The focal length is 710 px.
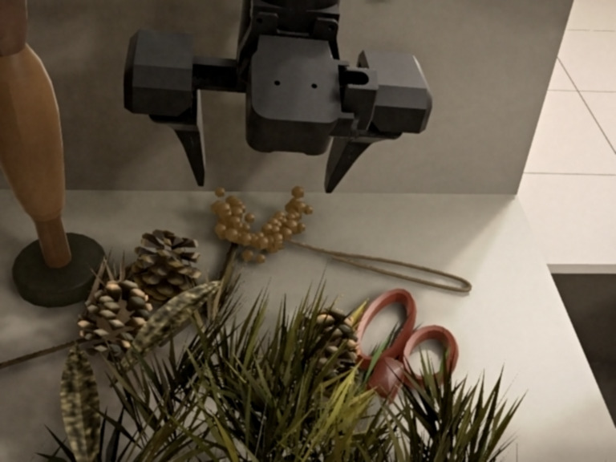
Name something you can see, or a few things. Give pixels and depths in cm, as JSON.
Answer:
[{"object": "brown pinecone", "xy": [159, 275], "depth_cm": 46.5}, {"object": "gold berry pick", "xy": [274, 237], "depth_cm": 51.8}]

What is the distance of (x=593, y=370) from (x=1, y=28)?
1.977 ft

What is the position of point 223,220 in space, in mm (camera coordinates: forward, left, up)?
(529, 63, 7)

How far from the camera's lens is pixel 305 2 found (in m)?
0.38

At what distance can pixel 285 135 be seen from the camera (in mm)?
377

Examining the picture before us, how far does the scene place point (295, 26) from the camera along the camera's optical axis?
15.45 inches

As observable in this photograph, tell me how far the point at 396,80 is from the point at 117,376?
23.8 cm

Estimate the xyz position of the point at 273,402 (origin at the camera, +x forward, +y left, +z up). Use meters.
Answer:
(0.331, 0.016, -0.080)

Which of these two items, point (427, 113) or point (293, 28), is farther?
point (427, 113)

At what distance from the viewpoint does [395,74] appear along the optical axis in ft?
1.45

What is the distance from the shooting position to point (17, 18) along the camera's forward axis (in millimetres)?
372

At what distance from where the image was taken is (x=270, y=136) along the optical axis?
0.38m

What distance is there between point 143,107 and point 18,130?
71 millimetres

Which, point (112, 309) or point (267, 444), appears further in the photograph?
point (112, 309)

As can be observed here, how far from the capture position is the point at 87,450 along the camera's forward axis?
13.91 inches

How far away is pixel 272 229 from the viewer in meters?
0.52

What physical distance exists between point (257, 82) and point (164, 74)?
0.217 feet
